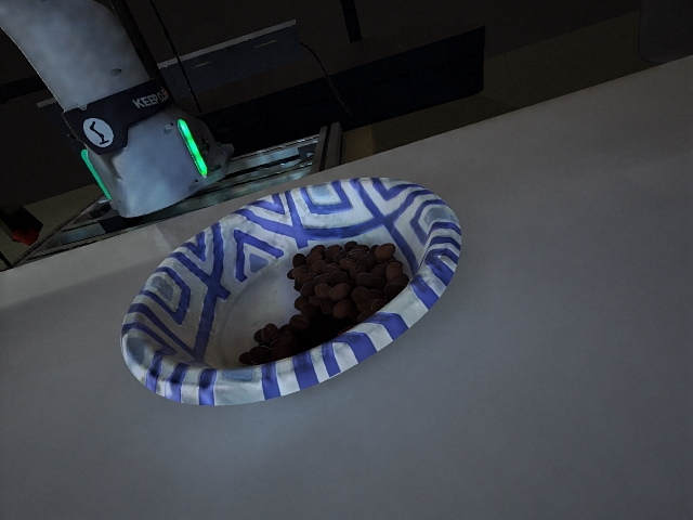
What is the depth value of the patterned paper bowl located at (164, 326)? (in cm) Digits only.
16.1

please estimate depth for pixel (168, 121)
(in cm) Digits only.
48.3

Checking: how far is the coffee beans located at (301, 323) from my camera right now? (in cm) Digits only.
17.5

